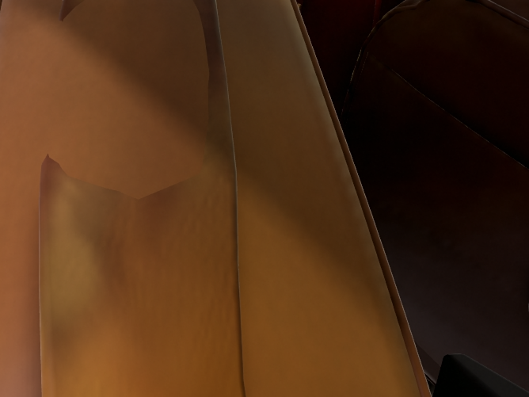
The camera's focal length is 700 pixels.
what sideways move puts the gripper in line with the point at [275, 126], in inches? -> right by 0.8 in
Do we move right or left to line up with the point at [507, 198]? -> right
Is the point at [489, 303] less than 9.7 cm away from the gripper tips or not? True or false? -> false
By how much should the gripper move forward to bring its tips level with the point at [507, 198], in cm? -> 10.0 cm
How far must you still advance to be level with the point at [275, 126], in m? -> 0.029 m
